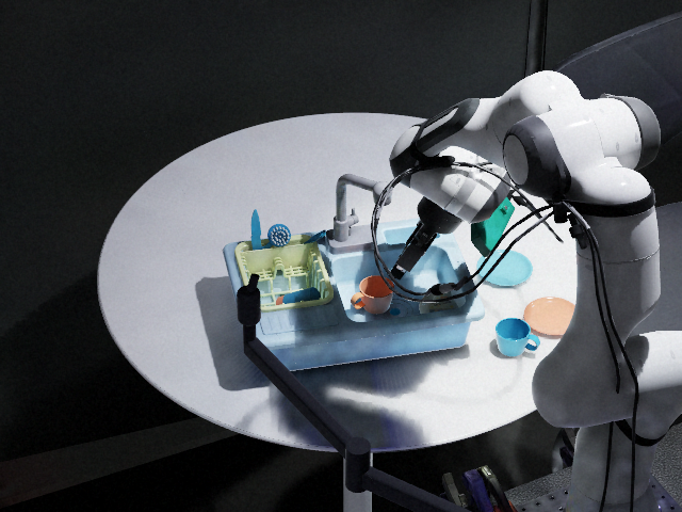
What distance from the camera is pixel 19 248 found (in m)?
4.300

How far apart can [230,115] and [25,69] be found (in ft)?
1.520

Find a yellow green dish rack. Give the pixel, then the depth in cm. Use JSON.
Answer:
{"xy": [292, 252], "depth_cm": 346.4}

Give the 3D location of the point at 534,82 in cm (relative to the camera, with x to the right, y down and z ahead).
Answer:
(26.5, -23.7, 280.4)

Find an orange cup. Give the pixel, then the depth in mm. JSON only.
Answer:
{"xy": [380, 297], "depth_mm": 3393}

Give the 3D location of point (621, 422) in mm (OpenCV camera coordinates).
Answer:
(391, 232, 2851)

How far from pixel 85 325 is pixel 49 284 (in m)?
0.154

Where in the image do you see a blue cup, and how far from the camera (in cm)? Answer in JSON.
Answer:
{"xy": [506, 336], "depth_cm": 342.9}

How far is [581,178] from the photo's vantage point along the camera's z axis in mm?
2700

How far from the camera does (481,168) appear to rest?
3073 mm

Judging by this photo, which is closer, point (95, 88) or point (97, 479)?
point (95, 88)

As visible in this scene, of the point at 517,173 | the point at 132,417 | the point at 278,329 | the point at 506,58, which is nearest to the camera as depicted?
the point at 517,173

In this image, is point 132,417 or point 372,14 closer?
point 372,14

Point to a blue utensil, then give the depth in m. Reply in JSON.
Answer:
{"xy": [277, 232], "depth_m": 3.440}

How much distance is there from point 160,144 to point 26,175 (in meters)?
0.285

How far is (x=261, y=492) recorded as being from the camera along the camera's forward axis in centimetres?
463.2

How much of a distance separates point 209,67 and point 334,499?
1062mm

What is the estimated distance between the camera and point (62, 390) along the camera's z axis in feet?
15.048

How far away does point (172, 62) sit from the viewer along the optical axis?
413.7 cm

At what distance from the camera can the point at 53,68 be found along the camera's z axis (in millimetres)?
4053

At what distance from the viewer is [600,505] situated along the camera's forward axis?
2867 mm
